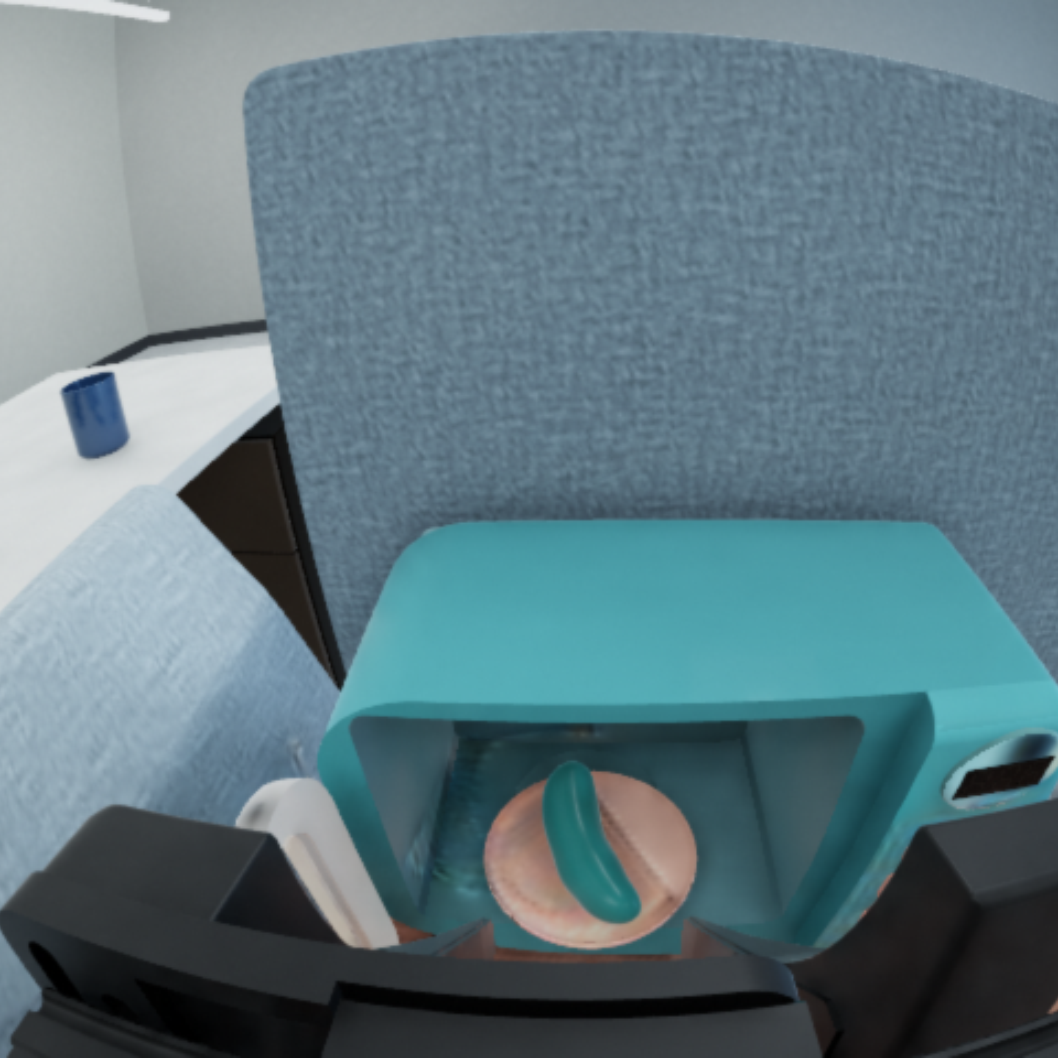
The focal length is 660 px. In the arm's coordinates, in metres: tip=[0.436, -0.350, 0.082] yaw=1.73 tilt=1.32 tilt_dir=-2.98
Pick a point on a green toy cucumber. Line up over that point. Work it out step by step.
Green toy cucumber: pixel (571, 799)
Spot straight below the gripper: (586, 1045)
Error right in the picture ≈ -0.005 m
Error up in the picture ≈ 0.080 m
Picture right, in the arm's axes = (cos(yaw), sin(yaw)) = (cos(1.73), sin(1.73)) = (-0.159, 0.987)
Picture up, in the arm's axes = (-sin(yaw), cos(yaw)) = (-0.987, -0.159)
Move = error right × picture right + error up × picture up = -0.005 × (-0.159, 0.987) + 0.080 × (-0.987, -0.159) = (-0.078, -0.018) m
New position = tip + move = (0.436, -0.350) + (-0.078, -0.018) = (0.358, -0.368) m
Distance to move = √((-0.078)² + (-0.018)²) = 0.080 m
Lined up already (within 0.02 m)? 0.080 ≥ 0.02, so no
